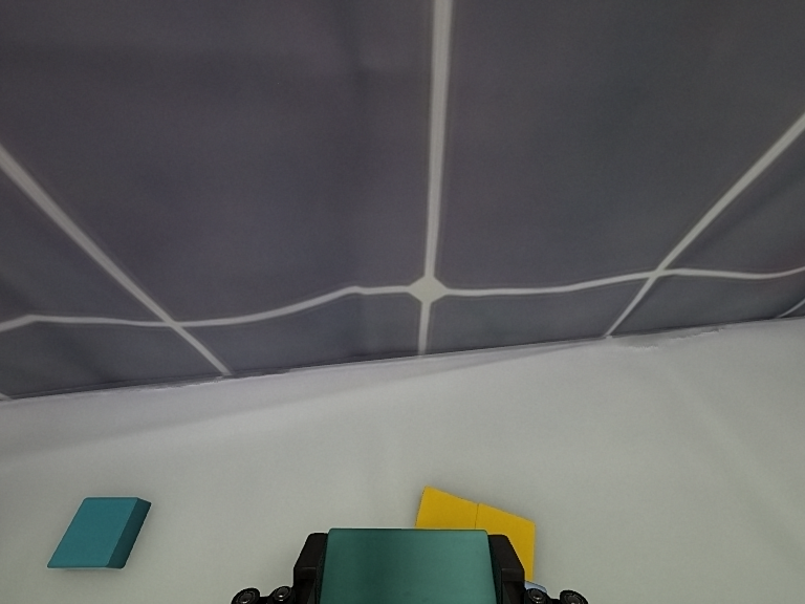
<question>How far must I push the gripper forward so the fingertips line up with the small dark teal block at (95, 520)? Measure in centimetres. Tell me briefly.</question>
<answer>5.6 cm.</answer>
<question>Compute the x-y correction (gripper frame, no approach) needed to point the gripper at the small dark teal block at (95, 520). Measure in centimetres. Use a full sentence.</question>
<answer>The gripper should go 16.6 cm to the left and 2.0 cm down.</answer>
